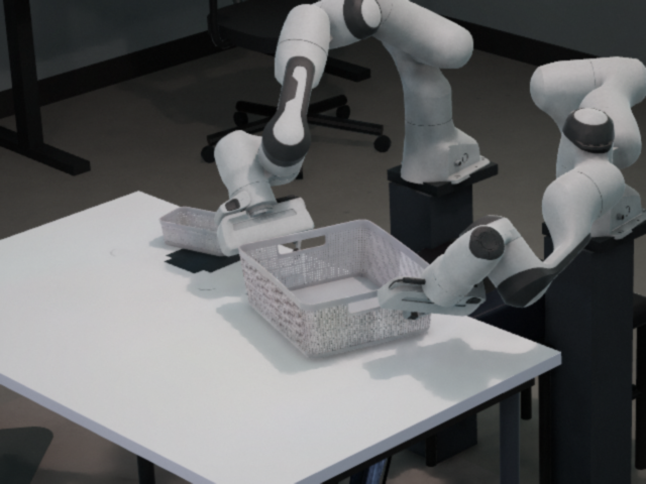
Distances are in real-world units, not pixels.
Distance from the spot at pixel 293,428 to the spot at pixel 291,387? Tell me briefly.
Roughly 0.16m.

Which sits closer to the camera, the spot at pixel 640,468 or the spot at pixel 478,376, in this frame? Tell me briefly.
Should be the spot at pixel 478,376.

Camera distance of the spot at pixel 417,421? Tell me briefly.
3.89m, roughly.

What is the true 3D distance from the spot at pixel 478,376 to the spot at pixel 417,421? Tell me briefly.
I'd say 0.21m.

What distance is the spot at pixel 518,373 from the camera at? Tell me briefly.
It's roughly 4.05m from the lens.

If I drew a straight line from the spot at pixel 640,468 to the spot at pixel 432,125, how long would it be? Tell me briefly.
roughly 0.99m

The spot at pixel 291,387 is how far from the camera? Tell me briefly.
Estimated at 4.04m.

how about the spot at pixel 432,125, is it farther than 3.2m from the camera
Yes.

